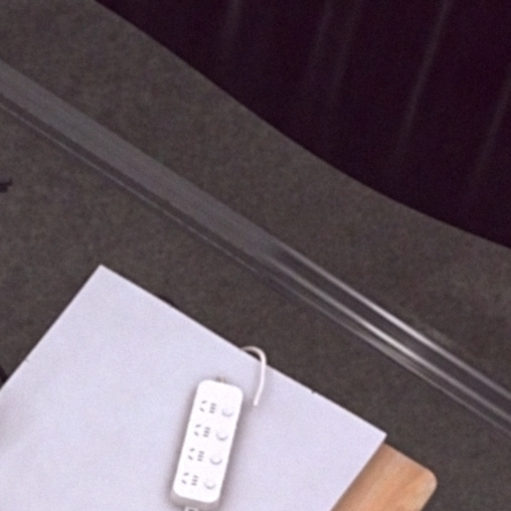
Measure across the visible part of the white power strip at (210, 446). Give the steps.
Actual span ≈ 6.9 cm
Edge pixels: (184, 440), (230, 452)
Apparent span = √((230 − 184)² + (452 − 440)²) = 48 px
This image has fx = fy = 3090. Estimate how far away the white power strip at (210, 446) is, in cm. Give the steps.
Distance = focal length × actual span / apparent span = 3090 × 6.9 / 48 = 444.2 cm
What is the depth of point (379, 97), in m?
5.321
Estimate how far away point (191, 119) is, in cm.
561.6
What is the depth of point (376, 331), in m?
5.346
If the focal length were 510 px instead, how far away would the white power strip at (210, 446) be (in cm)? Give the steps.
Distance = focal length × actual span / apparent span = 510 × 6.9 / 48 = 73.3 cm
